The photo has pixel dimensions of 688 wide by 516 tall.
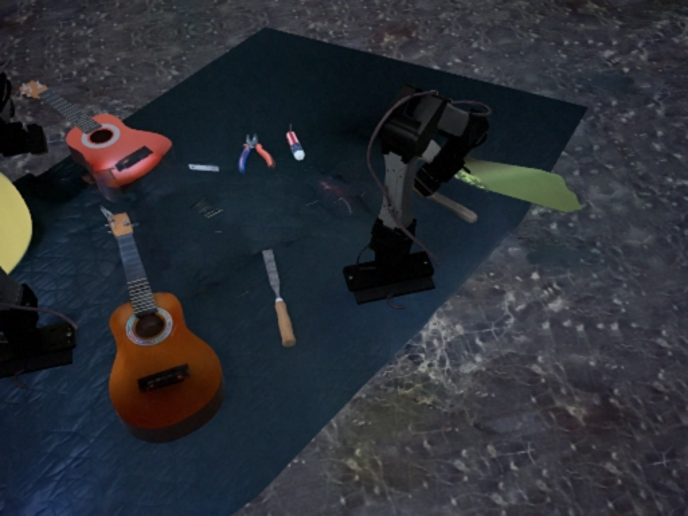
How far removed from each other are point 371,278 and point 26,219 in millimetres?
800

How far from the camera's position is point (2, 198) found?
1748 millimetres

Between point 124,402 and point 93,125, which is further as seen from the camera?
point 93,125

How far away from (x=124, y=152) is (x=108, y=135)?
0.388 ft

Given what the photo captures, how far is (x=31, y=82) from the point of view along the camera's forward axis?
2.267 meters

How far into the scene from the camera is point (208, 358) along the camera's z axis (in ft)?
5.236

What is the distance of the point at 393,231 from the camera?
1680mm

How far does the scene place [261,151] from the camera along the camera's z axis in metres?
2.084

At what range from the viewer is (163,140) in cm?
205.8

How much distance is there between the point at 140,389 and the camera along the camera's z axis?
154.5cm

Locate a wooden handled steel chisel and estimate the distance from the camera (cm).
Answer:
(269, 257), 183.4 cm

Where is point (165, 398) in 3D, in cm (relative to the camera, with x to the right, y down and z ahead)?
(-34.6, 27.3, 153.6)

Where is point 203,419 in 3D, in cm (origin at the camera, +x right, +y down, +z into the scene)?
(-27.5, 31.7, 154.7)

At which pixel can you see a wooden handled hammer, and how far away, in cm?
[469, 218], 189.7 cm

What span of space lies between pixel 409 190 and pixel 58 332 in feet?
2.656

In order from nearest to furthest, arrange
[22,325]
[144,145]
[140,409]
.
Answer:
[140,409] → [22,325] → [144,145]

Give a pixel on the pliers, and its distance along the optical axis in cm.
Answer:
[245, 153], 207.6 cm

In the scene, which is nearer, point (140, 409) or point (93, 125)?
point (140, 409)

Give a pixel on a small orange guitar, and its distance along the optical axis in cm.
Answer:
(159, 371), 157.8 cm

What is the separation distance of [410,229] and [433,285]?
15.4cm

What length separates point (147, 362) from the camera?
159.3cm
